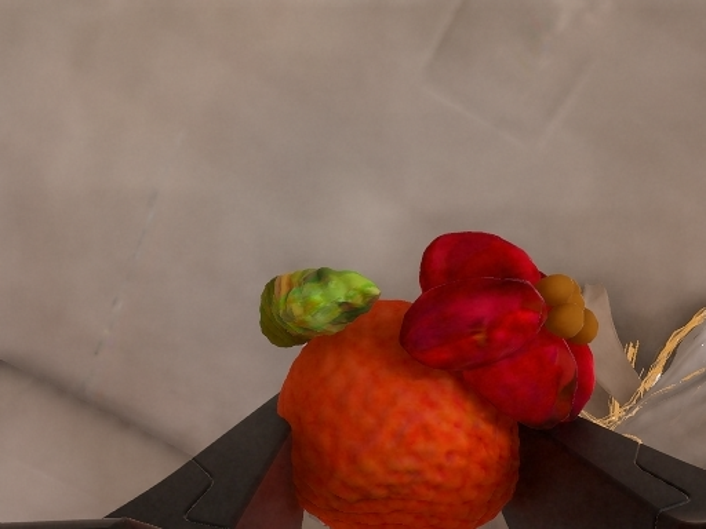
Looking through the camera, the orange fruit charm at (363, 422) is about 77 mm away.
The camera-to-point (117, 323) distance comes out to 166 mm.
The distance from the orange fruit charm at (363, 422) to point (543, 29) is 103 mm.
